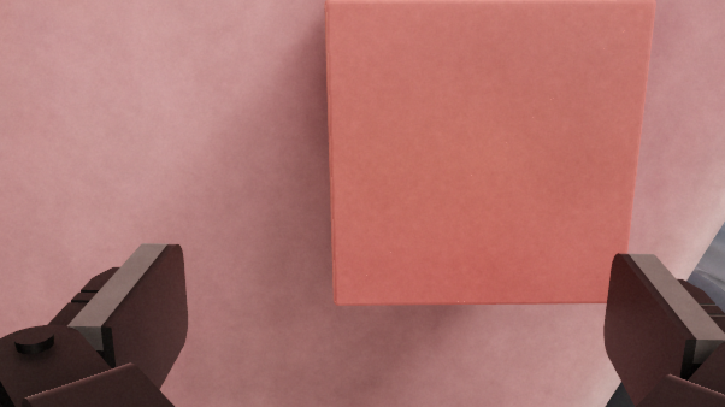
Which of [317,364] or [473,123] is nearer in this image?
[473,123]

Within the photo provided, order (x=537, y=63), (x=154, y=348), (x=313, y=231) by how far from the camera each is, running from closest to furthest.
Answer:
1. (x=154, y=348)
2. (x=537, y=63)
3. (x=313, y=231)

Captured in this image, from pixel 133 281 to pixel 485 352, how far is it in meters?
0.161

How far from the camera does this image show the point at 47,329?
10.3 centimetres

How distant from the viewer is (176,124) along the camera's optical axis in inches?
9.15

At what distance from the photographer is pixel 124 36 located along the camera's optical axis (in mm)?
224

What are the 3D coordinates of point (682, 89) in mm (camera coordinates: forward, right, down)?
(225, 101, -36)

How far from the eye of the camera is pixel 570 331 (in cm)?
25.3

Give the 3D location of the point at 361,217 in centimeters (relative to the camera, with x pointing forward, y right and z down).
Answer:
(17.1, 0.0, 0.3)

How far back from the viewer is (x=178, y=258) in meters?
0.143

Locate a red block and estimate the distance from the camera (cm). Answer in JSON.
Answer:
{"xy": [458, 195], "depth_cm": 16.8}

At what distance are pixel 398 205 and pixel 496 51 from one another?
42 millimetres

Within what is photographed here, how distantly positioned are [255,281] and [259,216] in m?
0.024

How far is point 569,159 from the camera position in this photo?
0.541 ft

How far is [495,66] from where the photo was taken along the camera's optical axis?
0.158m

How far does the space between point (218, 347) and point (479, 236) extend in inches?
4.92

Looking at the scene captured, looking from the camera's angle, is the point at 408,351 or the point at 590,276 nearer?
the point at 590,276

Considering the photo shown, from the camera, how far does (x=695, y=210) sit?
0.238 meters
